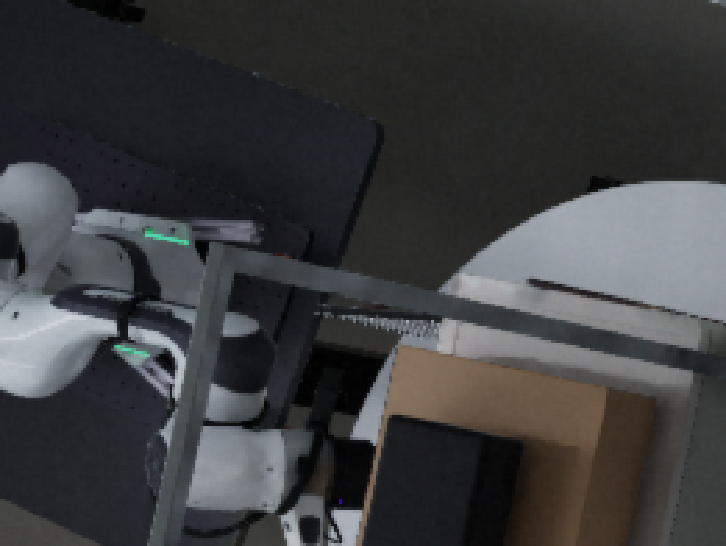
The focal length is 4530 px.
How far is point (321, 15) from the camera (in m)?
6.598
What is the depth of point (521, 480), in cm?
443.1
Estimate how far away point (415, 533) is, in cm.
440.3
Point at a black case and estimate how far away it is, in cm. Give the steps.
Position in the image: (413, 525)
Edges: (370, 504), (505, 532)
Apparent size = sqrt((505 - 370)**2 + (532 - 504)**2) = 138 px
True size ~ 13.6 cm
Distance = focal length * true size / apparent size = 4530 * 13.6 / 138 = 446.4 cm
